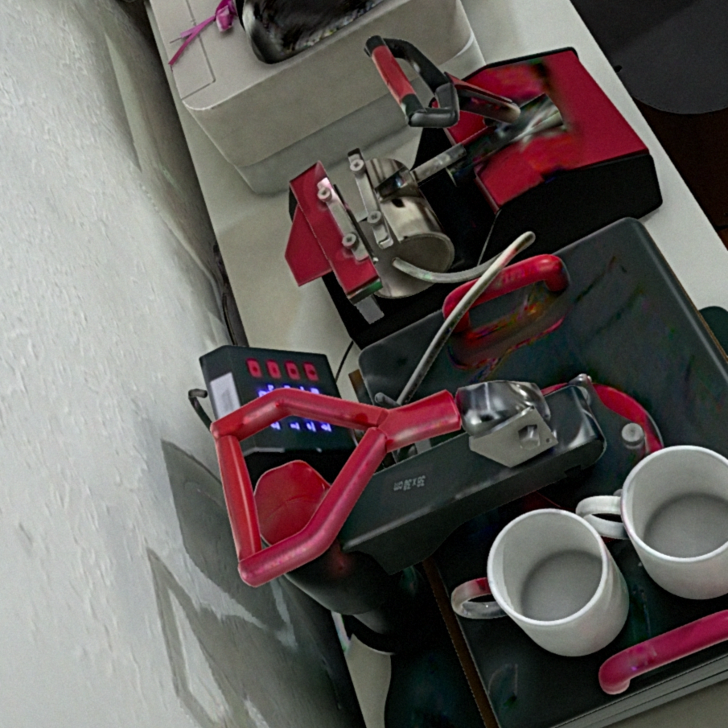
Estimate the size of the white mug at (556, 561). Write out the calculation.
True span: about 9.0 cm
Edges: (527, 634), (576, 514)
Span in the image = sqrt((576 - 527)^2 + (634 - 514)^2) = 130 px
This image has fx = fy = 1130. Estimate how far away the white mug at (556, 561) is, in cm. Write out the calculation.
Depth = focal length * true span / span in the image = 1130 * 9.0 / 130 = 78.2 cm
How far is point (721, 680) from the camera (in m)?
0.932
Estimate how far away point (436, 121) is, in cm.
97.5
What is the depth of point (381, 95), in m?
1.264
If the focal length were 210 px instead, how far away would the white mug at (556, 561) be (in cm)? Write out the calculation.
Depth = focal length * true span / span in the image = 210 * 9.0 / 130 = 14.5 cm
